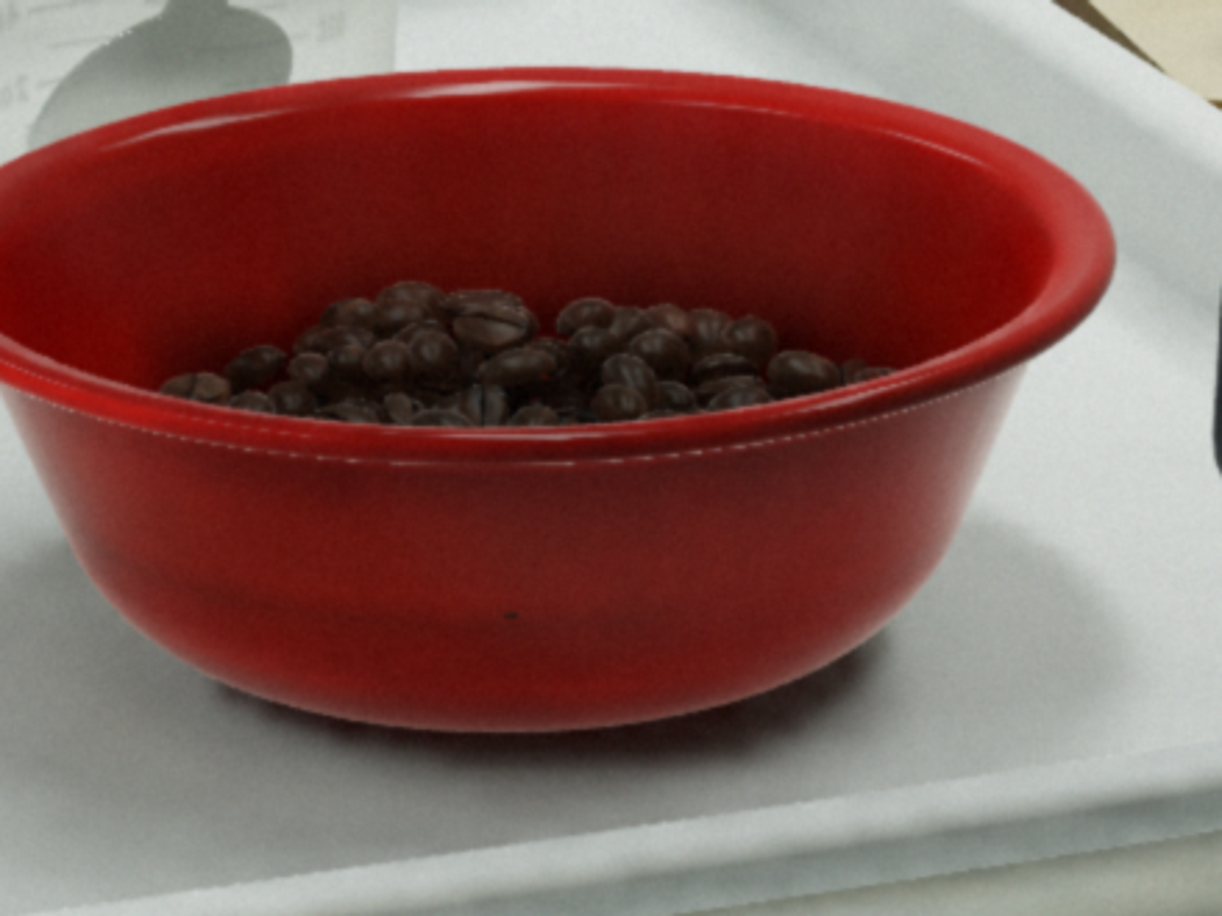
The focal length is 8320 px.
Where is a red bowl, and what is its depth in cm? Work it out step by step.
Location: (755, 207)
Edge pixels: (3, 399), (1012, 399)
Size in the image = 1012 - 3 = 1009 px
Physical size ~ 13.3 cm
Depth = focal length * physical size / size in the image = 8320 * 13.3 / 1009 = 109.7 cm
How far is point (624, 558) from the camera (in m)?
1.07
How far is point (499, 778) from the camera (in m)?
1.10
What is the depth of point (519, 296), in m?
1.20
